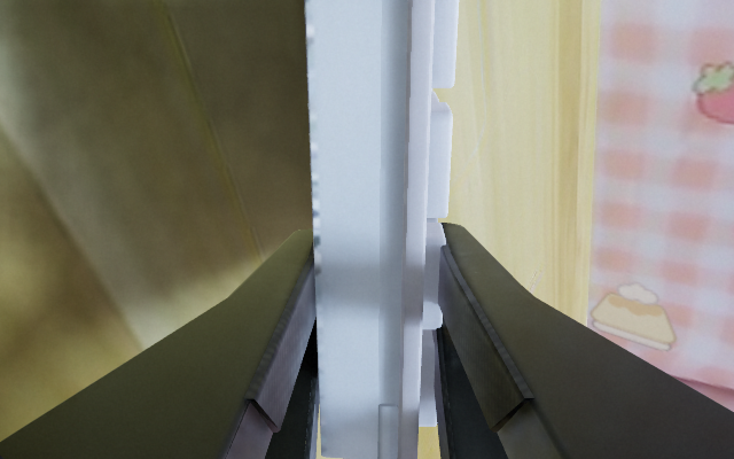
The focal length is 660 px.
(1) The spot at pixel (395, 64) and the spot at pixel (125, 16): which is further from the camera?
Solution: The spot at pixel (125, 16).
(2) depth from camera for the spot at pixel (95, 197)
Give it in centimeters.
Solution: 13.4 centimeters.
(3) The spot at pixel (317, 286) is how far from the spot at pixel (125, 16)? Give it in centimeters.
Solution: 7.3 centimeters.
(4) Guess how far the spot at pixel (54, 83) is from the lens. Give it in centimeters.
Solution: 12.1 centimeters.
